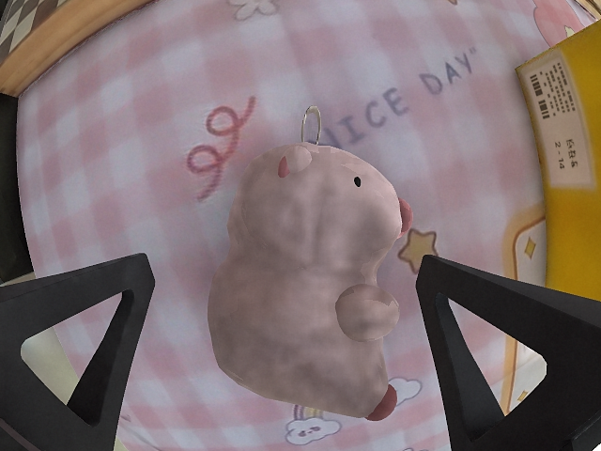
1. Quick one: depth of the pink plush toy at [315, 261]?
1: 4.1 cm
2: 1.3 cm
3: 2.3 cm
4: 7.1 cm
4
2. How much distance separates the camera from the point at [120, 289]?
1: 1.7 cm
2: 0.8 cm
3: 6.9 cm
4: 3.4 cm
3
3. Guess how far the point at [466, 351] is from the lens.
1: 3.3 cm
2: 6.4 cm
3: 1.7 cm
4: 0.9 cm
2
4. The point at [373, 211] — depth?
1: 7.3 cm
2: 34.7 cm
3: 16.0 cm
1
5. Is the point at [238, 230] more distant from the camera than 4 cm?
1: Yes
2: No
1
6. How far away does the point at [315, 380] sit from the point where this was shot?
1: 4.5 cm
2: 6.7 cm
3: 9.9 cm
4: 3.0 cm
2
7. Range to the point at [442, 374]?
1: 1.4 cm
2: 3.0 cm
3: 0.7 cm
4: 6.5 cm
4
